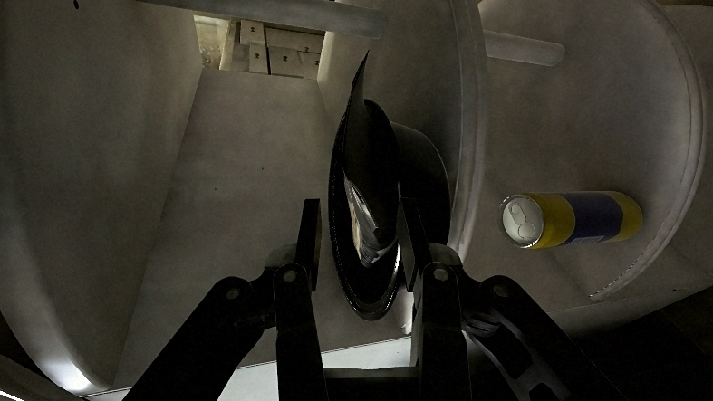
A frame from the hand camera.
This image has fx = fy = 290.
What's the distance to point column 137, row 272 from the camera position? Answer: Roughly 25.5 cm.
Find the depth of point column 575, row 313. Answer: Roughly 40.8 cm.
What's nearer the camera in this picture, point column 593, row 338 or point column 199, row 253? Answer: Point column 199, row 253.
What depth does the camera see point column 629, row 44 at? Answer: Roughly 32.7 cm.
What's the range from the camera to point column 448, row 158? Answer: Roughly 21.4 cm.
